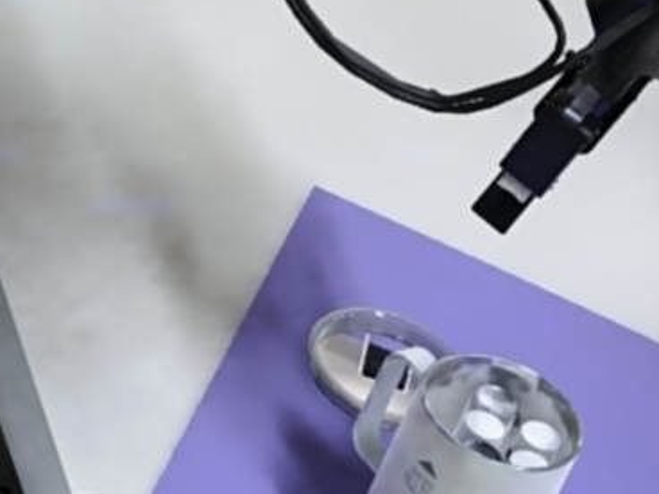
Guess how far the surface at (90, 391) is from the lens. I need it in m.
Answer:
3.30 m
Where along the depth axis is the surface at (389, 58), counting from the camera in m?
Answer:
3.61 m
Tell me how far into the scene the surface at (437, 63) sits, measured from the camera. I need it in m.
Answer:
3.63 m
